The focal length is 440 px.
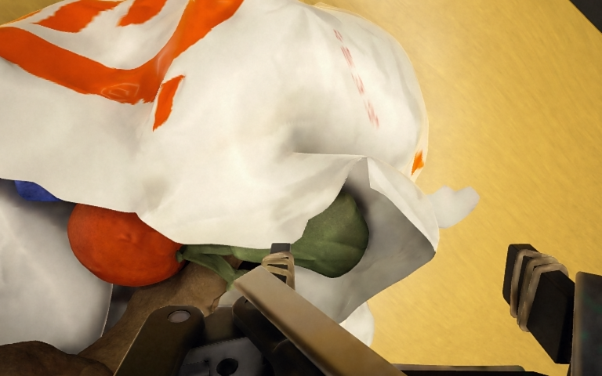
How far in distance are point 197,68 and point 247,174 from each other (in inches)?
2.21

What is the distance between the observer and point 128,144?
0.23 meters

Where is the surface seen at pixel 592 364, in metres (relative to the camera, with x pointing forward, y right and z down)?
(0.080, 0.052, 0.032)

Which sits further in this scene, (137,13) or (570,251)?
(570,251)

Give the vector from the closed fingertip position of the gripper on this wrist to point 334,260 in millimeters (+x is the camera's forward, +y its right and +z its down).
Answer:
(91, -15, 16)

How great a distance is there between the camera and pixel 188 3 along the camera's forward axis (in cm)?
23.5

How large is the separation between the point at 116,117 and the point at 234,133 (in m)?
0.08

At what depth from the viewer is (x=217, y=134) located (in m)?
0.21

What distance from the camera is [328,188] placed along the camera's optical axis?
208 millimetres

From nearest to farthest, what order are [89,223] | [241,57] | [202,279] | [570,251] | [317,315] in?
[317,315] → [241,57] → [89,223] → [202,279] → [570,251]

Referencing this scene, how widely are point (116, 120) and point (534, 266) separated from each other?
8.46 inches

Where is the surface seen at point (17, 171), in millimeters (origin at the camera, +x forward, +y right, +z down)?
(225, -143, -8)

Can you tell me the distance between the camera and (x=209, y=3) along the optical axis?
0.751 ft

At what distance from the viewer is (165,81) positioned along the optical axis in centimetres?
21.8

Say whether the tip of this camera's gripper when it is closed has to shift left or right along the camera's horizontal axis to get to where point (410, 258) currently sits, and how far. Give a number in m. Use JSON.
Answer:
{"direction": "right", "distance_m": 0.021}

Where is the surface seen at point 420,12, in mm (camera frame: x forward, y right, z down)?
(362, 97, -143)

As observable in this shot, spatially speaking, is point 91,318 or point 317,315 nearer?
point 317,315

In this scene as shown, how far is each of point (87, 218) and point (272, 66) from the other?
0.14 m

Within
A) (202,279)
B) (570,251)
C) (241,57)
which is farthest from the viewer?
(570,251)

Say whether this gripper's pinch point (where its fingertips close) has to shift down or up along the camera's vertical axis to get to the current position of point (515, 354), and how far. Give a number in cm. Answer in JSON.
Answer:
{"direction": "down", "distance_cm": 14.2}

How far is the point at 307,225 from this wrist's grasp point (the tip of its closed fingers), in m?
0.08

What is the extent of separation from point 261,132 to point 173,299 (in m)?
0.13

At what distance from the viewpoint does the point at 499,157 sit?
40.1 centimetres

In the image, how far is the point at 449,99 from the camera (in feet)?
1.25

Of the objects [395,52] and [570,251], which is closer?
[395,52]

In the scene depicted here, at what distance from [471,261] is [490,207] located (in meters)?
0.05

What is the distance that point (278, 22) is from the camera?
0.738ft
